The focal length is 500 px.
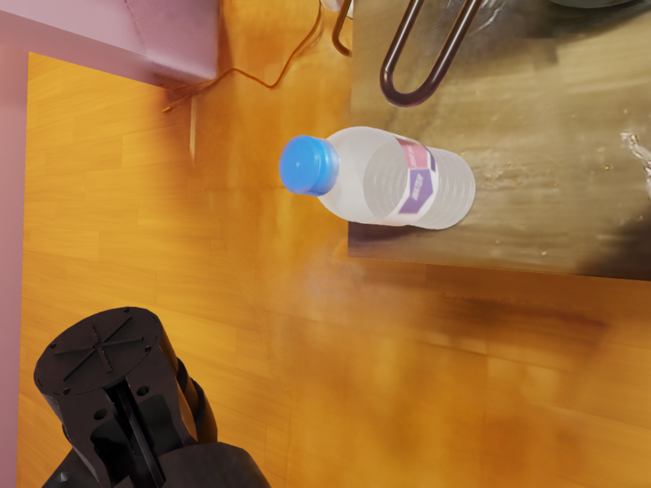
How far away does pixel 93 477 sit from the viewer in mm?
265

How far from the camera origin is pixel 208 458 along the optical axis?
17.8cm

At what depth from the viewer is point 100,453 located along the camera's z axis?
22.0 cm

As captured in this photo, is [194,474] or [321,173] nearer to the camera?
[194,474]

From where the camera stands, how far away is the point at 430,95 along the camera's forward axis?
0.791ft

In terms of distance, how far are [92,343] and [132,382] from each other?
0.045m

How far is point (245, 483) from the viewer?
174 millimetres

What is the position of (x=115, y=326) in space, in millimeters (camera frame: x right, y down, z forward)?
(-115, 45, 273)

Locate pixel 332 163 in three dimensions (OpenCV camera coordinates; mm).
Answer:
(4, -44, 276)

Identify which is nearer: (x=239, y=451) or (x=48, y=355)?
(x=239, y=451)

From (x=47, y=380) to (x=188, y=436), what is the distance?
3.55 inches

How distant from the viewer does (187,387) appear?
0.281m

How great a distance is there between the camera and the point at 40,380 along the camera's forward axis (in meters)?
0.247

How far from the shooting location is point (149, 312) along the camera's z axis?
280mm

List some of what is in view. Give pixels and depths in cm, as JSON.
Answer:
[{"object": "water bottle", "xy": [388, 174], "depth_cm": 29.6}, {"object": "metal melting pot", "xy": [461, 33], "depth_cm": 23.1}]

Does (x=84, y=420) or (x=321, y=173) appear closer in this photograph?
(x=84, y=420)

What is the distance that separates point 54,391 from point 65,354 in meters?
0.025

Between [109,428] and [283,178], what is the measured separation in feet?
0.504
